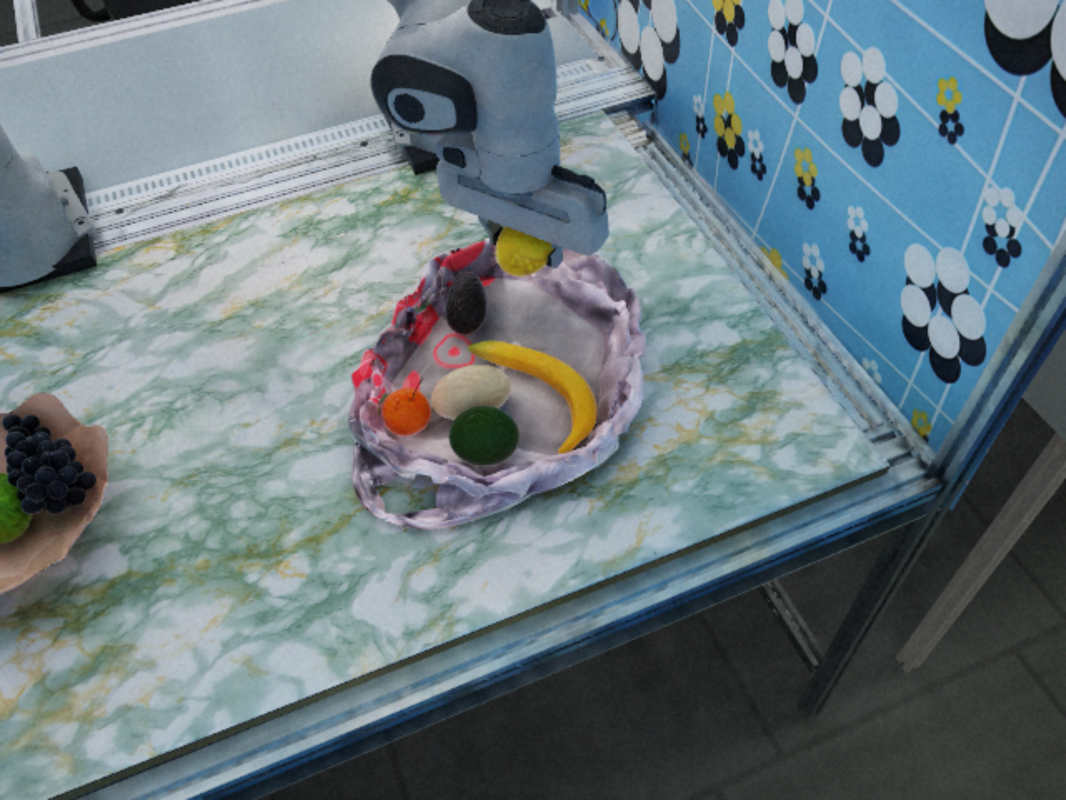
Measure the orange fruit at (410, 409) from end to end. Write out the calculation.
True span ≈ 5.2 cm
Edges: (384, 423), (427, 401)
Span in pixels = √((427 − 384)² + (423 − 401)²) = 48 px
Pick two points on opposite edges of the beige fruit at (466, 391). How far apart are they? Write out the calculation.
True span ≈ 8.7 cm
Edges: (431, 400), (509, 380)
Span in pixels = √((509 − 431)² + (400 − 380)²) = 81 px
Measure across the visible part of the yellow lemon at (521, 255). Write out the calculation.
True span ≈ 6.0 cm
Edges: (496, 246), (546, 264)
Span in pixels = √((546 − 496)² + (264 − 246)²) = 53 px
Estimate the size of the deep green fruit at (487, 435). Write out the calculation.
True span ≈ 7.4 cm
Edges: (448, 435), (519, 435)
Span in pixels = 519 − 448 = 71 px
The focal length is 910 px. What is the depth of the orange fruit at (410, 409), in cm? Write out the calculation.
Depth = focal length × true span ÷ span in pixels = 910 × 5.2 ÷ 48 = 98.6 cm
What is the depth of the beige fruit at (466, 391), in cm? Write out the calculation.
Depth = focal length × true span ÷ span in pixels = 910 × 8.7 ÷ 81 = 97.7 cm
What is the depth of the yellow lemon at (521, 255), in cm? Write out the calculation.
Depth = focal length × true span ÷ span in pixels = 910 × 6.0 ÷ 53 = 103.0 cm
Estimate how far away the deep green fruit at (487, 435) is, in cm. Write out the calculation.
Depth = focal length × true span ÷ span in pixels = 910 × 7.4 ÷ 71 = 94.8 cm
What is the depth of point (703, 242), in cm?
118.6
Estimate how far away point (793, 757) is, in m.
1.517
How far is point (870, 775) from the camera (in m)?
1.495
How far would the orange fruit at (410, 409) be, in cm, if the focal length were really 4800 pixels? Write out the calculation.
Depth = focal length × true span ÷ span in pixels = 4800 × 5.2 ÷ 48 = 520.0 cm
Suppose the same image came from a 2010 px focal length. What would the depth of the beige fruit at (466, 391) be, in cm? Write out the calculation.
Depth = focal length × true span ÷ span in pixels = 2010 × 8.7 ÷ 81 = 215.9 cm
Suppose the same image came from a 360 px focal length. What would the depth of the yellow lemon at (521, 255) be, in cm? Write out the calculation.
Depth = focal length × true span ÷ span in pixels = 360 × 6.0 ÷ 53 = 40.8 cm
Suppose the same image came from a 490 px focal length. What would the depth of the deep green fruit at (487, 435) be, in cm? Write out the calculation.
Depth = focal length × true span ÷ span in pixels = 490 × 7.4 ÷ 71 = 51.1 cm
